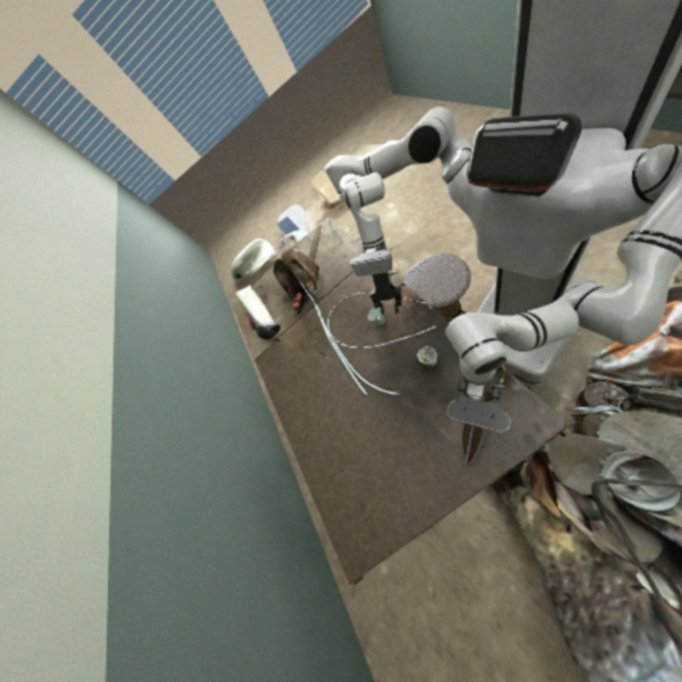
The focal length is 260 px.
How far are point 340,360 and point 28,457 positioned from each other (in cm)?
93.1

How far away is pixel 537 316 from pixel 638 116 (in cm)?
42.2

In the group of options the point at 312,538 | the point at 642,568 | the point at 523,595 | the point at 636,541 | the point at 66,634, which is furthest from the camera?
the point at 312,538

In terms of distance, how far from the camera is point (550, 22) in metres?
0.42

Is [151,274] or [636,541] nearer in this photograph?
[636,541]

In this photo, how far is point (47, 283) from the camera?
1.17 m

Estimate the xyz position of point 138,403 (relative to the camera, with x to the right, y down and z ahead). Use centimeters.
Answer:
(-87.0, 26.7, 112.6)

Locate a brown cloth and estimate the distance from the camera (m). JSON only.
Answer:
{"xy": [289, 283], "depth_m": 1.144}

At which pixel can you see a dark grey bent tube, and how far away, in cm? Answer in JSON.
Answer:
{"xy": [612, 515], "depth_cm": 80.6}

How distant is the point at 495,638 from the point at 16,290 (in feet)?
7.68

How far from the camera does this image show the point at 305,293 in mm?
1144

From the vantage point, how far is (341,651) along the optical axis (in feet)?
3.60

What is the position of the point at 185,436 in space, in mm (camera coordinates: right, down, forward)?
(-716, 435, 1207)

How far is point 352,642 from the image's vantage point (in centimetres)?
117.0

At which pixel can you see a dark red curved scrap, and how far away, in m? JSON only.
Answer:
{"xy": [535, 468], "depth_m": 0.947}

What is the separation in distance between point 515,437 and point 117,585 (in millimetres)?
1105

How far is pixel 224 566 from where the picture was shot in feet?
3.13

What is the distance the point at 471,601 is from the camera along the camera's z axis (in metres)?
1.11

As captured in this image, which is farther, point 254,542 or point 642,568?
point 254,542

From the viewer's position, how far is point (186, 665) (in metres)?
0.70

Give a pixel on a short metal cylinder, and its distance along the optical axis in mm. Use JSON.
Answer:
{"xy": [599, 396], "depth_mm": 1135}
